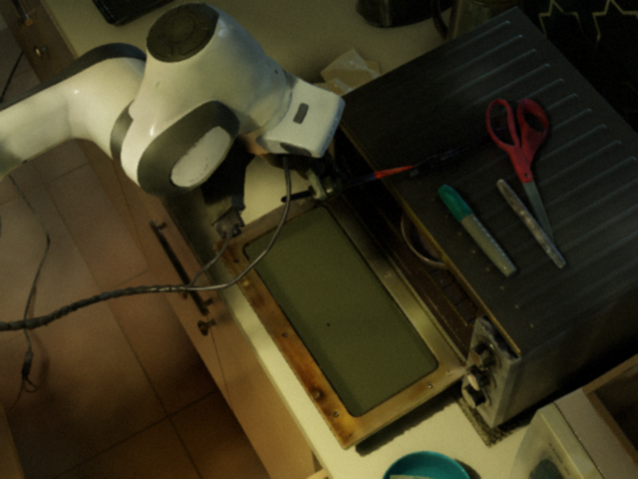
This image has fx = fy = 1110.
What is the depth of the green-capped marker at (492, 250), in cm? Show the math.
Actual span ≈ 8.9 cm
Opposite edges: (465, 216), (512, 275)
Apparent span = √((512 − 465)² + (275 − 216)²) = 75 px
Distance from the camera = focal length × actual span ÷ apparent span = 1110 × 8.9 ÷ 75 = 131.7 cm
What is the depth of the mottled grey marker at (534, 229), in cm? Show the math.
Actual span ≈ 13.3 cm
Opposite edges: (498, 180), (563, 267)
Apparent span = √((563 − 498)² + (267 − 180)²) = 109 px
Distance from the camera = focal length × actual span ÷ apparent span = 1110 × 13.3 ÷ 109 = 135.4 cm
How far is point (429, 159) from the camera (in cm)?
137.5
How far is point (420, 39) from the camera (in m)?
1.790
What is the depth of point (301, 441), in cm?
158.3
